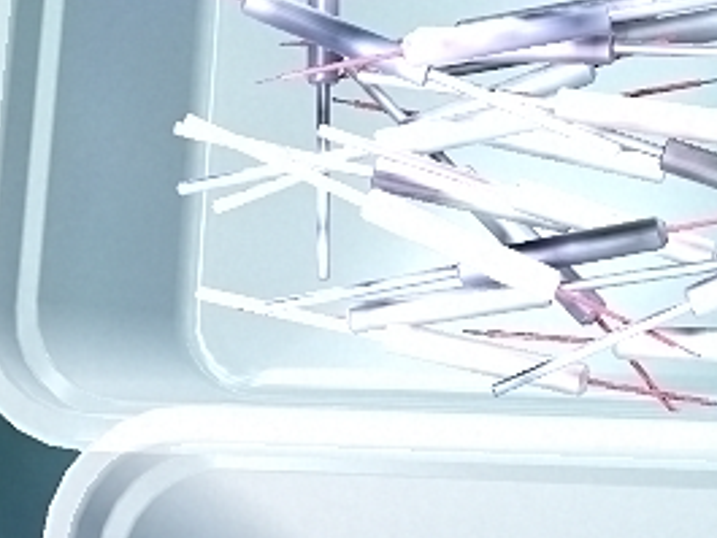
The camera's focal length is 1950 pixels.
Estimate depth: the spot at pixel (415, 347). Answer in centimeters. roughly 34.3 centimetres
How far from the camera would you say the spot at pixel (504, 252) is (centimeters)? roughly 33.4 centimetres
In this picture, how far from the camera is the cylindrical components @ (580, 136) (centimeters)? roughly 33.8 centimetres
